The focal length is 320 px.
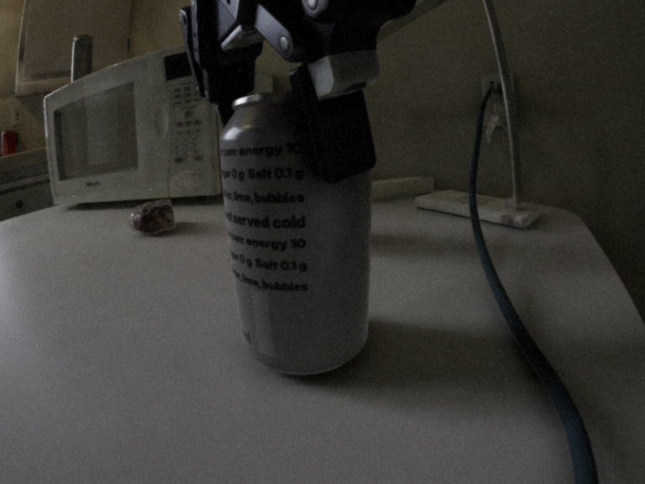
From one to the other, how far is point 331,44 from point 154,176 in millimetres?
586

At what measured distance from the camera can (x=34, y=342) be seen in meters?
0.145

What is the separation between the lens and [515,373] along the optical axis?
0.129 metres

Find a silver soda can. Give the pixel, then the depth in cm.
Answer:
[301,307], 12.4 cm

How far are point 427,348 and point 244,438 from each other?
102 millimetres

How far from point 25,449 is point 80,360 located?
0.226 ft

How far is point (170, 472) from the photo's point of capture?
0.280 feet

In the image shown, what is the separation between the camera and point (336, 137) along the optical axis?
0.093m

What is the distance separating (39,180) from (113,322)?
4.104 ft

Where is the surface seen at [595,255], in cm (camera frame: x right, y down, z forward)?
(29.9, 1.5, 26.4)

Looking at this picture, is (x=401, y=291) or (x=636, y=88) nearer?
(x=401, y=291)

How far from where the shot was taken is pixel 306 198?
0.364 feet

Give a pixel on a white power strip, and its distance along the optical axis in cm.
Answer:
(419, 184), 59.9 cm

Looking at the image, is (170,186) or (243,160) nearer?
(243,160)

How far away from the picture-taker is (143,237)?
1.214ft

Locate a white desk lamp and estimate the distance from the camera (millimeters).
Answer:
(523, 218), 354 millimeters

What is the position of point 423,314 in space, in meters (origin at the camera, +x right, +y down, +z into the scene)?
(0.063, 0.045, 0.190)

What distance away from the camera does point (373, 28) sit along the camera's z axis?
0.232 feet

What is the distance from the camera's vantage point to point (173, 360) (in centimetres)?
14.9
